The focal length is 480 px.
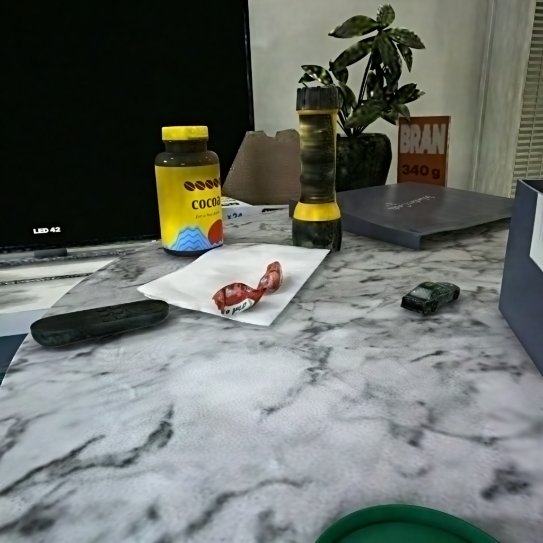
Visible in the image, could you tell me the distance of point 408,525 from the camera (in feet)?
0.679

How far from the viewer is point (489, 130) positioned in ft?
5.008

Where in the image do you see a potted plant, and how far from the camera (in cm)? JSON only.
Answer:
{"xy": [353, 168], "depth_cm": 105.1}

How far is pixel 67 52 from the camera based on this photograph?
0.962 meters

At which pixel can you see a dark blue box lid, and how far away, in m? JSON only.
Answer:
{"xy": [412, 219], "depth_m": 0.693}

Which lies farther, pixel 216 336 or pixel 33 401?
pixel 216 336

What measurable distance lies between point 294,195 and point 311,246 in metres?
0.518

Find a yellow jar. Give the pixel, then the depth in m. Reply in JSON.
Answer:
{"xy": [179, 199], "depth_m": 0.583}

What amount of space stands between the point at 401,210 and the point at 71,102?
702 millimetres

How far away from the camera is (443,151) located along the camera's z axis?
100.9cm

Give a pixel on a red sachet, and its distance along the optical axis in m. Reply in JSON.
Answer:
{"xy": [272, 279], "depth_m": 0.468}

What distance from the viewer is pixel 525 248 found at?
0.362m

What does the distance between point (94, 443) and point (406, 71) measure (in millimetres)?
1452

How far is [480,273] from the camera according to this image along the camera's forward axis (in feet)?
1.734

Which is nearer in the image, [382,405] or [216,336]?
[382,405]

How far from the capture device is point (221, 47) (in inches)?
40.94

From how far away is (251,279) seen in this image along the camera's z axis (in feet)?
1.690

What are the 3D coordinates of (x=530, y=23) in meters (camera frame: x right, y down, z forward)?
(0.726, -0.697, 1.346)

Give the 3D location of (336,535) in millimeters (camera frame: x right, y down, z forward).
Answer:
(27, 111, 202)

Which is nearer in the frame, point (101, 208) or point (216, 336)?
point (216, 336)

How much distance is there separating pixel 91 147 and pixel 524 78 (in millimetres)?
1215
